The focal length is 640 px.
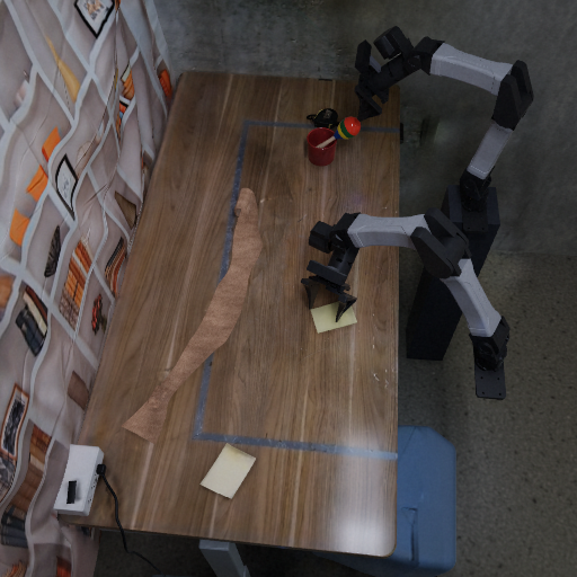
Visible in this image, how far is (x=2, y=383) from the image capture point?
42.76 inches

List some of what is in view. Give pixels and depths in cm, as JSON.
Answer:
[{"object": "black tape measure", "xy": [323, 115], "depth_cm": 200.8}, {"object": "yellow sticky notes", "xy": [233, 475], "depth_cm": 142.5}, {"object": "tan wrap", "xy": [250, 246], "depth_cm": 176.8}, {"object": "white power box", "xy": [87, 477], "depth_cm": 138.8}]

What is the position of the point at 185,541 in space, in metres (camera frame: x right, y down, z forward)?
(-0.351, 0.860, 2.183)

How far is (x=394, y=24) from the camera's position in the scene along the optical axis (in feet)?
6.45

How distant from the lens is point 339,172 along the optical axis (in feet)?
6.29

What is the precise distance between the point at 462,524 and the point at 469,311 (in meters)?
1.10

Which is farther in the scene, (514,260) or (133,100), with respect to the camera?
(514,260)

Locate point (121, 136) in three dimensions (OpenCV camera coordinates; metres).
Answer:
(-0.440, -0.398, 1.687)

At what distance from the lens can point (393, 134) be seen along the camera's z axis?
6.568ft

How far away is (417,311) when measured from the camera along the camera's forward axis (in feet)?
7.64

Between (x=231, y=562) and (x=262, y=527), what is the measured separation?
21.5 cm

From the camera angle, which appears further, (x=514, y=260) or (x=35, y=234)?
(x=514, y=260)

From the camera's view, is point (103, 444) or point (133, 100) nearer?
point (103, 444)

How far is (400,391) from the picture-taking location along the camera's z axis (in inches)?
97.23

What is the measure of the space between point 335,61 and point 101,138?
93.8 cm

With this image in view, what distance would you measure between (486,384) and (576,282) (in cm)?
142.7

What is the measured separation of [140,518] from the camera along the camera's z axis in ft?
4.54

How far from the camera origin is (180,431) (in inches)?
58.65
